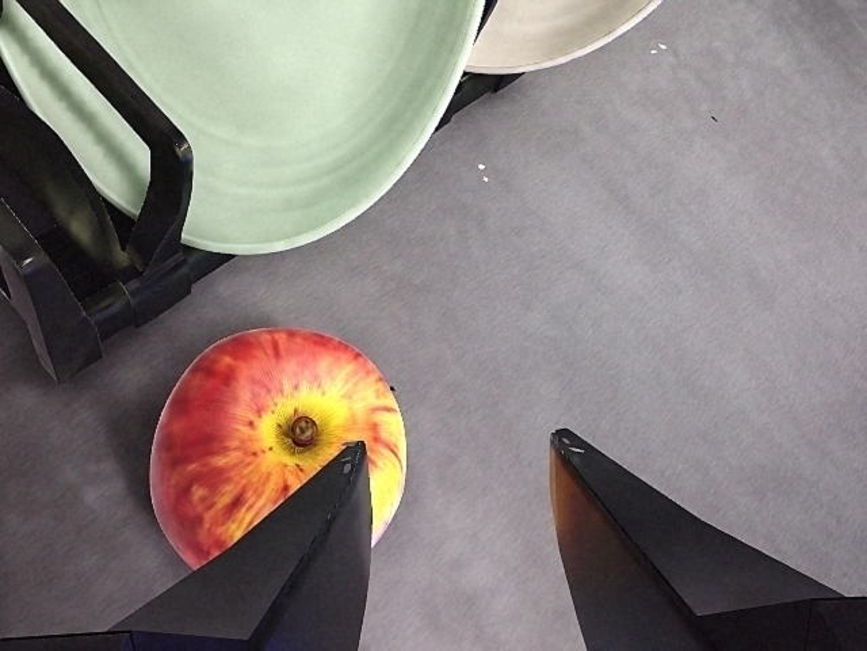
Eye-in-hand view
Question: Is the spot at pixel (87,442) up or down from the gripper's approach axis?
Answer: Down.

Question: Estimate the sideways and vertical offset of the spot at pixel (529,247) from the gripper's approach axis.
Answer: Right by 3.7 cm; down by 2.5 cm.

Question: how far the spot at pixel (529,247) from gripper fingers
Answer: About 21.1 cm.

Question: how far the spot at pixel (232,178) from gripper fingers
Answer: About 17.3 cm.

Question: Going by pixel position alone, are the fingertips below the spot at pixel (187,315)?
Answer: Yes.

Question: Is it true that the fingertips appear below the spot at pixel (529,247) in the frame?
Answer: Yes.

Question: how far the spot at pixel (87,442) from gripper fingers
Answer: About 16.9 cm.

